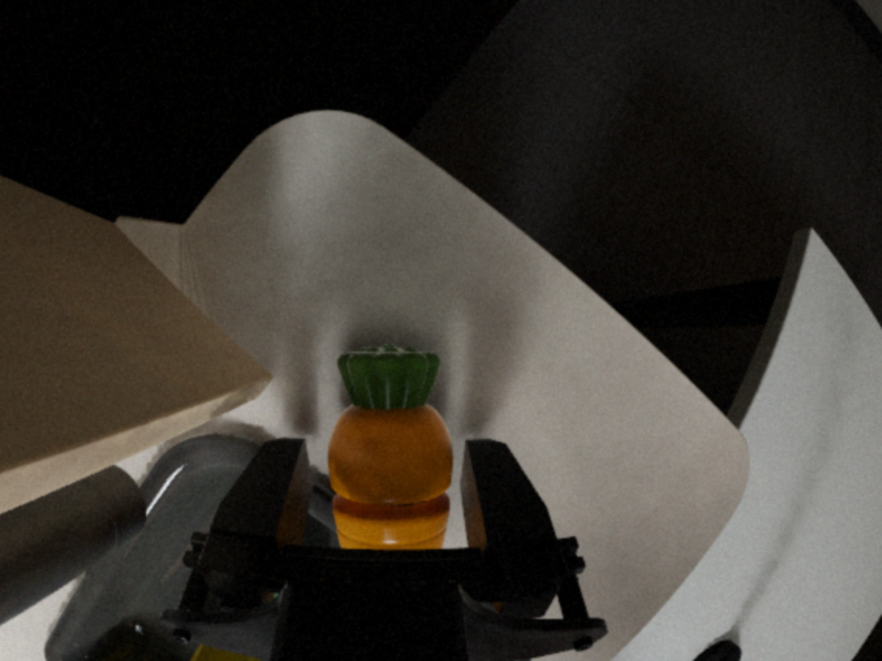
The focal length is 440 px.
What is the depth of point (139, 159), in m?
0.73
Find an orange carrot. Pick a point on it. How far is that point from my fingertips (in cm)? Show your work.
Where the fingertips would meet: at (385, 459), depth ≈ 13.1 cm
Orange carrot: at (375, 506), depth ≈ 11.4 cm
Forward = object depth − fingertip depth = 11.4 − 13.1 = -1.7 cm
Right of the fingertips ≈ -0.2 cm
Down from the fingertips ≈ 0.8 cm
Total distance = √(forward² + right² + down²) = √((-1.7)² + (-0.2)² + 0.8²) = 1.9 cm
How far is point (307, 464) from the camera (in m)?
0.13
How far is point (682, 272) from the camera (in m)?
0.72
